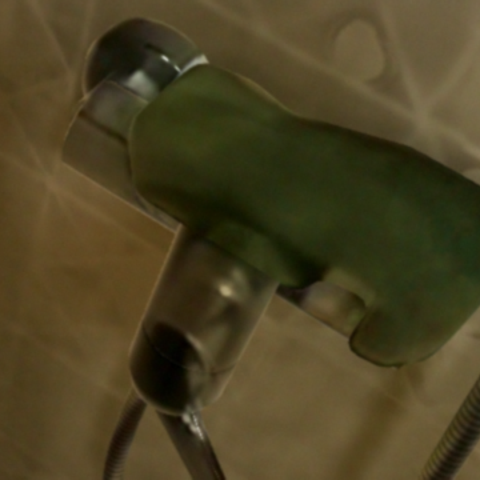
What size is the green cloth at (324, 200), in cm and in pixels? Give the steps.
Physical span ≈ 14.1 cm
Endpoints: (168, 85), (475, 311)
Span in pixels = √((475 − 168)² + (311 − 85)²) = 381 px
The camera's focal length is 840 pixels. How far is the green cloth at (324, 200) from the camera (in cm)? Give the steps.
Depth = focal length × physical span ÷ span in pixels = 840 × 14.1 ÷ 381 = 31.1 cm
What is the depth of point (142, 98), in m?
0.35
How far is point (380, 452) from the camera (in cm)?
46.3
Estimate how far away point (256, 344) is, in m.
0.46
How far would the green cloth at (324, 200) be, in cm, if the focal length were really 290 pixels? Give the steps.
Depth = focal length × physical span ÷ span in pixels = 290 × 14.1 ÷ 381 = 10.7 cm
